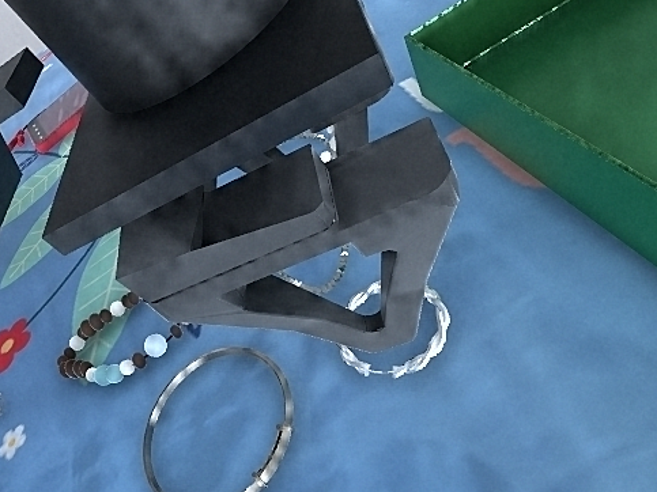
Query: If I'm looking through this camera, how far away is the bead bracelet @ (71, 367) (cm)? A rough figure will do. Write numbers in words.
Result: Twenty-six centimetres.
Query: Depth reading at the spot at pixel (140, 18) (cm)? A rough figure will do. Write numbers in words.
Result: Nine centimetres.
Query: How far does the camera sit from the silver hoop earring @ (435, 348) (cm)? A rough figure will do. Write numbers in words.
Result: Twenty centimetres.
Query: From where this photo was taken, how far away is the thin silver bangle @ (271, 464) (cm)? A rough figure will do. Write numbers in words.
Result: Nineteen centimetres.
Query: What's the camera depth reading for the spot at pixel (120, 143) (cm)? A rough figure will do. Write numbers in words.
Result: Ten centimetres.
Query: From the camera, how far is the spot at pixel (212, 6) (cm)? A rough figure will do. Write numbers in words.
Result: Nine centimetres.
